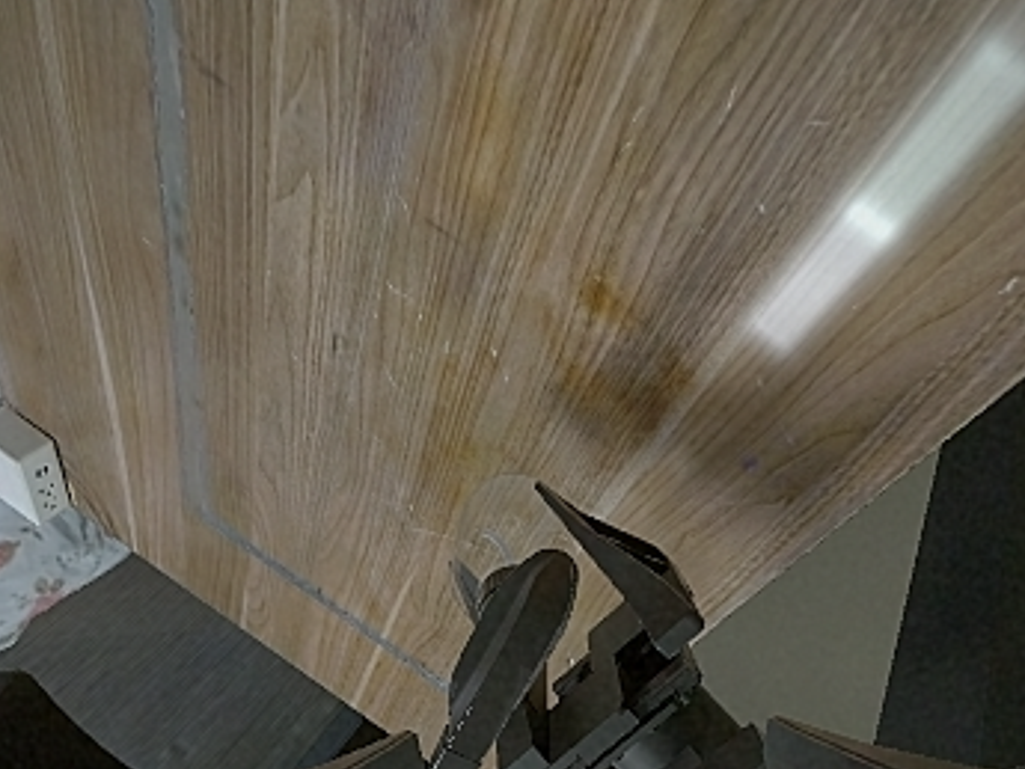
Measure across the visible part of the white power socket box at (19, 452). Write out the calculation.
Physical size ~ 15.3 cm
Opposite edges: (1, 407), (47, 521)
Size in the image = sqrt((47 - 1)**2 + (521 - 407)**2) = 123 px
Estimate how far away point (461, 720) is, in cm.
26.4
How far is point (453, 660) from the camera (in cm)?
74.7
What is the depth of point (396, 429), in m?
0.55
